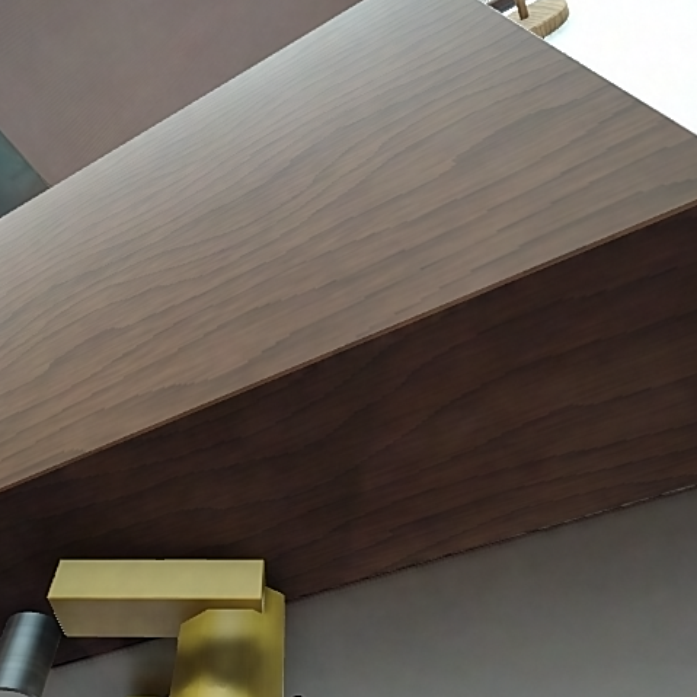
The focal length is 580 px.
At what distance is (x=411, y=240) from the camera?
62 mm

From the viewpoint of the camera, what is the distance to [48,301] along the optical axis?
104 mm

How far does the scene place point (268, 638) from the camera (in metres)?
0.071

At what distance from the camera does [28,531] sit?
0.069 metres

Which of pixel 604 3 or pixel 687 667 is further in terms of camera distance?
pixel 604 3

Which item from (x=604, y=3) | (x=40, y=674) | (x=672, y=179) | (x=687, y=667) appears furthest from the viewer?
(x=604, y=3)

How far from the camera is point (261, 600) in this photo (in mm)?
71

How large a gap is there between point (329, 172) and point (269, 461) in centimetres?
4.5

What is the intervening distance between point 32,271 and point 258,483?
0.298 feet

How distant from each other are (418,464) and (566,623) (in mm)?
45

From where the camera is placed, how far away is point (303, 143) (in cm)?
10.0

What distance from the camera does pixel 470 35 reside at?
0.098 m

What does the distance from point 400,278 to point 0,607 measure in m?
0.074

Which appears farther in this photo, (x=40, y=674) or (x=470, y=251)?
(x=40, y=674)

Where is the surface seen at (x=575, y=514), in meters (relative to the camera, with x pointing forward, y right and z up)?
(0.073, 0.027, -0.020)

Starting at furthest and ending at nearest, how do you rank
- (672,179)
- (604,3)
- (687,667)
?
(604,3)
(687,667)
(672,179)

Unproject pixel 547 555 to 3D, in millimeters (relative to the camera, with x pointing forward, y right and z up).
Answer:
(79, 25, -26)

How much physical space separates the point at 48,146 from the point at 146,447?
681 mm

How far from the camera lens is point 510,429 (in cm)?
6.3

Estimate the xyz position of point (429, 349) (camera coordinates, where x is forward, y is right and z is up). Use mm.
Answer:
(55, 7, 0)

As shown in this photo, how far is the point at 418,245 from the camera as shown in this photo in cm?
6.0

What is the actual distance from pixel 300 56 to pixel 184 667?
142mm

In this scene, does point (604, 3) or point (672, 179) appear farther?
point (604, 3)
